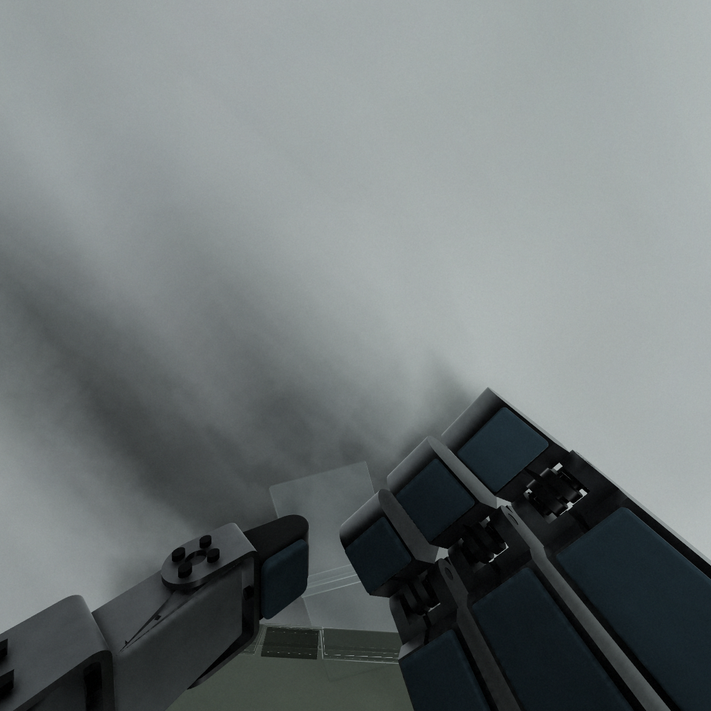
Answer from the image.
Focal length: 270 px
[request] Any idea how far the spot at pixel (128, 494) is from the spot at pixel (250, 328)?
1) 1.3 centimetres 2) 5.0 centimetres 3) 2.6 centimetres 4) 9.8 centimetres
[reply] 4
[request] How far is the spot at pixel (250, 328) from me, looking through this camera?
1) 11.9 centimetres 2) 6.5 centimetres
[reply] 1
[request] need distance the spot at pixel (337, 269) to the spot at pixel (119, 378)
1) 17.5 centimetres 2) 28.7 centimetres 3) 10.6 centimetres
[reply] 3
